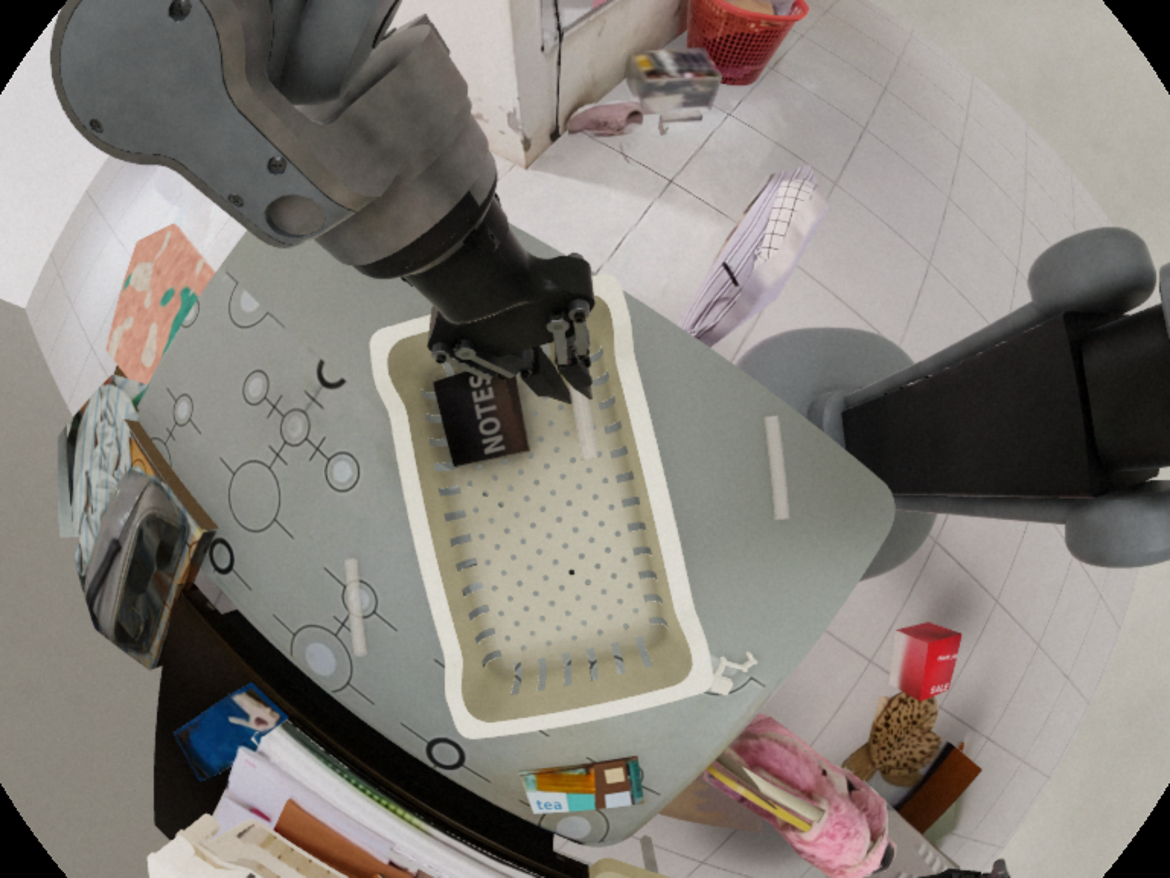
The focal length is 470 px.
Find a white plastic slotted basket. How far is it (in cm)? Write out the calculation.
Position in the image: (401, 345)
Edge pixels: (413, 541), (665, 481)
Apparent size = sqrt((665 - 413)^2 + (541 - 481)^2) = 259 px
Actual size: about 18.5 cm
Depth = focal length * actual size / apparent size = 470 * 18.5 / 259 = 33.6 cm
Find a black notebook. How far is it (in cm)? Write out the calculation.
Position in the image: (482, 410)
Edge pixels: (443, 423), (522, 406)
Apparent size = sqrt((522 - 443)^2 + (423 - 406)^2) = 81 px
Actual size: about 6.7 cm
Depth = focal length * actual size / apparent size = 470 * 6.7 / 81 = 38.9 cm
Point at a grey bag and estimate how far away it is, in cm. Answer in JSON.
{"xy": [140, 526], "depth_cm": 34.0}
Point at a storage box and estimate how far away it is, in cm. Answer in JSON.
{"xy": [683, 69], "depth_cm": 106.8}
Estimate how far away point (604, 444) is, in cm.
38.3
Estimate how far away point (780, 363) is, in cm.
85.7
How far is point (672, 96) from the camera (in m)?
1.147
